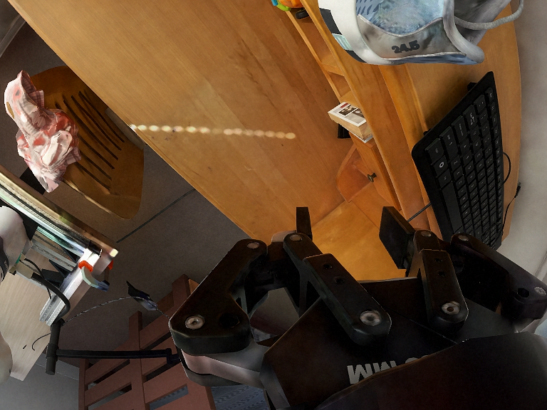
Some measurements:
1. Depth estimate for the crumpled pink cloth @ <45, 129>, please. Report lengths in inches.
16.6 inches
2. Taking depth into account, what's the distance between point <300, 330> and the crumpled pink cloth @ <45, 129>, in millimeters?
603 millimeters
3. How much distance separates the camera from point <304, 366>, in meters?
0.062 meters
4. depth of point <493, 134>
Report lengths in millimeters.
261 millimeters
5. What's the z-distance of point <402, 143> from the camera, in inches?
12.4 inches
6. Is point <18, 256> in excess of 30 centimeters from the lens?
yep
